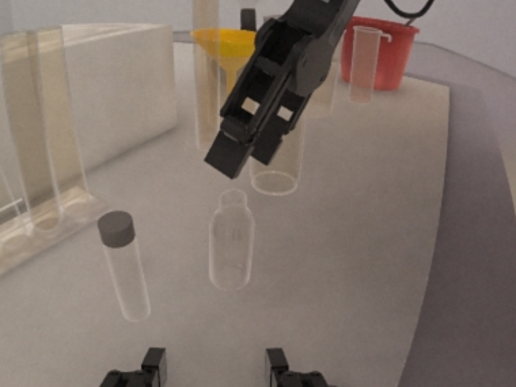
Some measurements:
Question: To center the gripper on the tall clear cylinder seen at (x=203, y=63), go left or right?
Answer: I'm going with left.

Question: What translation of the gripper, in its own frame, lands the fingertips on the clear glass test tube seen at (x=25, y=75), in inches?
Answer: You'd move 5.4 inches to the left, 6.5 inches up and 2.4 inches forward.

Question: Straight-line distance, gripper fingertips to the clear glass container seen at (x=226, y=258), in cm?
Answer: Around 9.1 centimeters, I'd say.

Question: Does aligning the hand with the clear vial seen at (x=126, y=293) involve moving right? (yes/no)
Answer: no

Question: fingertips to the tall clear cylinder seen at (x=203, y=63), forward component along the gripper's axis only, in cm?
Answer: Something like 23.3 centimeters.

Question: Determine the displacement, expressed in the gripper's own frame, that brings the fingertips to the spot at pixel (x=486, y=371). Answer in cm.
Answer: In the gripper's frame, the offset from the fingertips to the spot at pixel (x=486, y=371) is 18.5 centimeters to the right, 4.4 centimeters down and 2.1 centimeters forward.

